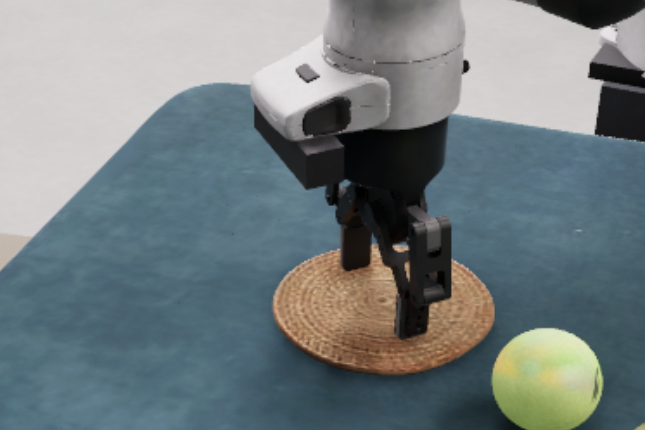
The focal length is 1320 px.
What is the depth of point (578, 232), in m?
1.008
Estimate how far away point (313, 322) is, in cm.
93.5
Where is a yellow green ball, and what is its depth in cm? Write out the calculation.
Pixel: (536, 385)
Edge pixels: (492, 380), (603, 380)
Apparent span = 603 − 492 = 111 px
Actual span ≈ 6.4 cm
Depth = focal length × actual span ÷ apparent span = 1320 × 6.4 ÷ 111 = 76.1 cm
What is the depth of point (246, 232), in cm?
104.6
